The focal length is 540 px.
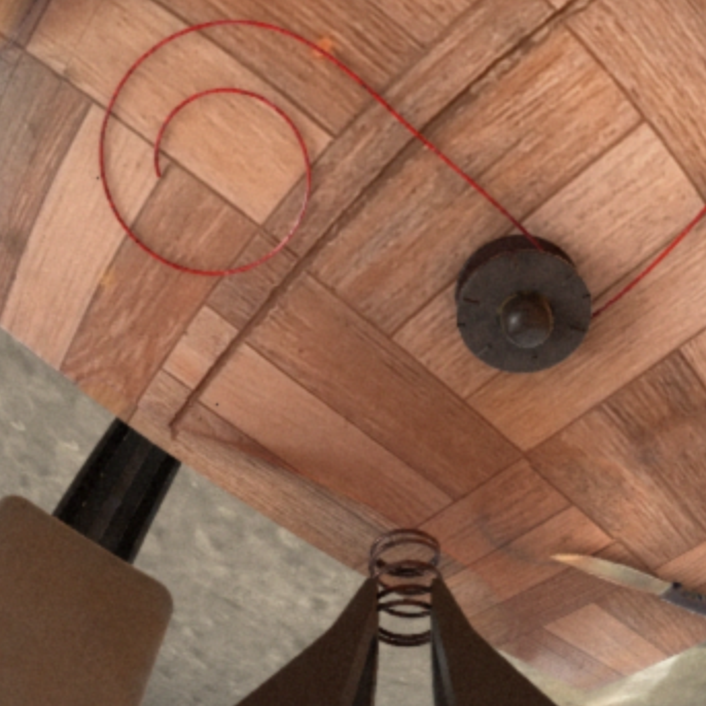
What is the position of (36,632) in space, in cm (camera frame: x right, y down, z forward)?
(-22.2, 17.6, 29.0)

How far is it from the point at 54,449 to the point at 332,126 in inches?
74.23

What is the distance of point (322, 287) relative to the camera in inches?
9.61

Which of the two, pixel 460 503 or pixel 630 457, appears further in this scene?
pixel 460 503

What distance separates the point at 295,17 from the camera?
0.186m

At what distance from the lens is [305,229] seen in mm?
231

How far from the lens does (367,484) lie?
0.302 meters

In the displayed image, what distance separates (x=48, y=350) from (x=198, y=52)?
18.4cm

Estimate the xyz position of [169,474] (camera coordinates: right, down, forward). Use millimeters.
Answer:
(-216, 135, 599)

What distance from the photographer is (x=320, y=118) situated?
0.676ft

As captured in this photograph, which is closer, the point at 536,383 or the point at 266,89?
the point at 266,89

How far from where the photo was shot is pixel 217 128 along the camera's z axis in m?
0.213

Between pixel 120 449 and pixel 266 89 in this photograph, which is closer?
pixel 266 89

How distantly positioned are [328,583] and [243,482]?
175.5 cm

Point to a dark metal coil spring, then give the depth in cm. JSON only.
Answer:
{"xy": [396, 571], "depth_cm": 15.9}

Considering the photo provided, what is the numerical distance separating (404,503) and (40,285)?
0.241m

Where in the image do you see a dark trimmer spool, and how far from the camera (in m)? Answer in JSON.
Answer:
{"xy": [538, 307], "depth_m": 0.198}

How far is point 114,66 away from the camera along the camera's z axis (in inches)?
7.94

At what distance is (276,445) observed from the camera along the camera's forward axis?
296 mm
